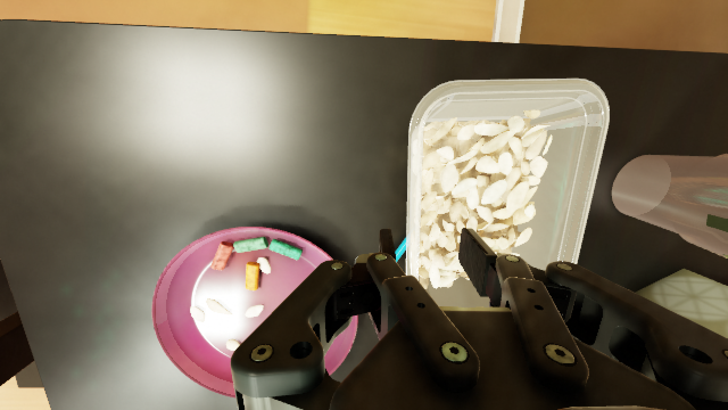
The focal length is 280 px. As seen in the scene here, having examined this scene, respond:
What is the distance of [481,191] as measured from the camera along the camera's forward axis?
240 mm

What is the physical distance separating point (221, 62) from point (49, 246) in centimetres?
23.0

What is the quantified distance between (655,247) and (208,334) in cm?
48.0

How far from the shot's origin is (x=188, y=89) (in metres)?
0.233

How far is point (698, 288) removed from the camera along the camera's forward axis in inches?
11.41

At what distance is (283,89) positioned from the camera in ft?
0.782

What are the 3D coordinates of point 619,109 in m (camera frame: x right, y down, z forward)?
(0.238, -0.089, 0.265)

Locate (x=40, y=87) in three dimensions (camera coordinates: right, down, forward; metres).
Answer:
(-0.255, -0.093, 0.224)

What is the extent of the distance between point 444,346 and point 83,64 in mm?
319

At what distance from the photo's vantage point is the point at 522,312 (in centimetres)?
8.3

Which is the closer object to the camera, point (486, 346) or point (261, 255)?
point (486, 346)

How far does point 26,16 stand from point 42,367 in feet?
3.405

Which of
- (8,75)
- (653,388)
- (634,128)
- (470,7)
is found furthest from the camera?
(470,7)

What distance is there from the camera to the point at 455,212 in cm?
23.4

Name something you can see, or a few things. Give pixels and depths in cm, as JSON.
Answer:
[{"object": "seed", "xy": [497, 187], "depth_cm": 22.7}, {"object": "sweet", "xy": [250, 268], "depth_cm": 26.3}]

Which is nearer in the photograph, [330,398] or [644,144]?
[330,398]

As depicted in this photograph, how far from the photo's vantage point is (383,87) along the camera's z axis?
0.244 metres

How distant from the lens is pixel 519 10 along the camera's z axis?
775 millimetres
